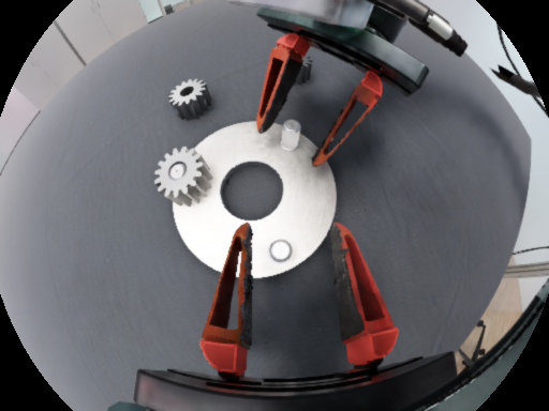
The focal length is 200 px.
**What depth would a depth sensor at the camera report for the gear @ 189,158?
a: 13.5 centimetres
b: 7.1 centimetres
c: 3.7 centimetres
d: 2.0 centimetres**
a

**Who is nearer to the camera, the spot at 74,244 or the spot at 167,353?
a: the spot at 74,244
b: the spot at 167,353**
b

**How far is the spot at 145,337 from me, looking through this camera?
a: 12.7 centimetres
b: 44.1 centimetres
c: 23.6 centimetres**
a

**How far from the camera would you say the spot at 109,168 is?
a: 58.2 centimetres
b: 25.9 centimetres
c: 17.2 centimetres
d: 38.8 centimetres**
c

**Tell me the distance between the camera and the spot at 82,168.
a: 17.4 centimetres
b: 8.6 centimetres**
a

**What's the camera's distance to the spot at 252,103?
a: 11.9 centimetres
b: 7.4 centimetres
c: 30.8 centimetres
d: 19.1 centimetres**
d

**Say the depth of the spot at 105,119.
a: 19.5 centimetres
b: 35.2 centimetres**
a

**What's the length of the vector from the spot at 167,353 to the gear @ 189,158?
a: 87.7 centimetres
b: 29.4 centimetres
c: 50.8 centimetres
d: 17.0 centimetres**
d

